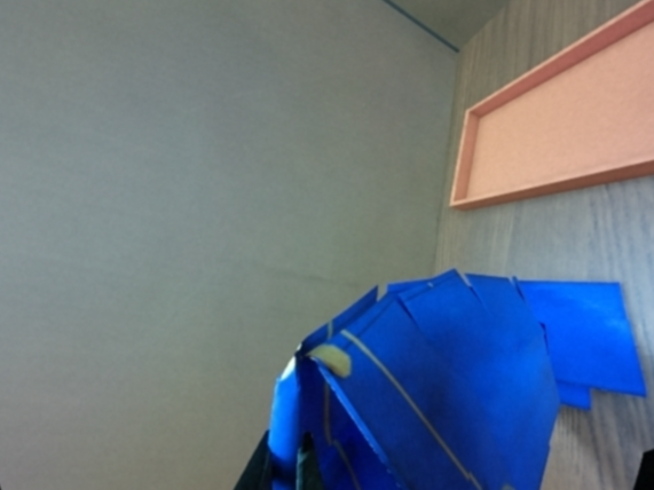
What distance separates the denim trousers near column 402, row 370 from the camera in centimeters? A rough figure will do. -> The camera is 12 cm from the denim trousers near column 402, row 370.
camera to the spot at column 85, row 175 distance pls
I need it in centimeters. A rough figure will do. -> Approximately 31 cm.
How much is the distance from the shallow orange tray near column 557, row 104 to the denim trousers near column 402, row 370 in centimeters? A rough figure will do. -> Roughly 53 cm.
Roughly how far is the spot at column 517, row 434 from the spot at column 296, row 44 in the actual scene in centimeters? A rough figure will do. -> They're about 65 cm apart.
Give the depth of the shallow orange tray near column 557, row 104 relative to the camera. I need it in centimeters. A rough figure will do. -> About 41 cm.
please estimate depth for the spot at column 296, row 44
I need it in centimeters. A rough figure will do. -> Roughly 47 cm from the viewpoint.
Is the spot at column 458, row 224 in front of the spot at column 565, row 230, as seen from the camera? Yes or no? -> No.
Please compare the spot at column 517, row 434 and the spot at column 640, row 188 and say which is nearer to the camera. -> Going with the spot at column 517, row 434.
